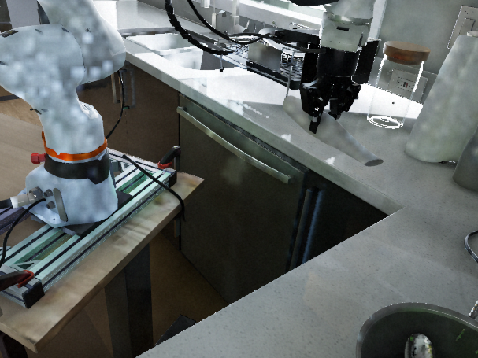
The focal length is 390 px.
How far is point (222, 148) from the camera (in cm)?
123.5
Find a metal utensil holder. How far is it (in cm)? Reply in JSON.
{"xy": [477, 153], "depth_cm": 81.5}
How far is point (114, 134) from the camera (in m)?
1.95
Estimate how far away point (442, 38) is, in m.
1.23
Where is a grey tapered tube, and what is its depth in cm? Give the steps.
Location: (335, 137)
Opposite edges: (325, 143), (338, 122)
Apparent size = sqrt((338 - 325)^2 + (143 - 122)^2) = 25 px
Actual size: about 4.8 cm
Depth = focal length * actual size / apparent size = 390 * 4.8 / 25 = 74.9 cm
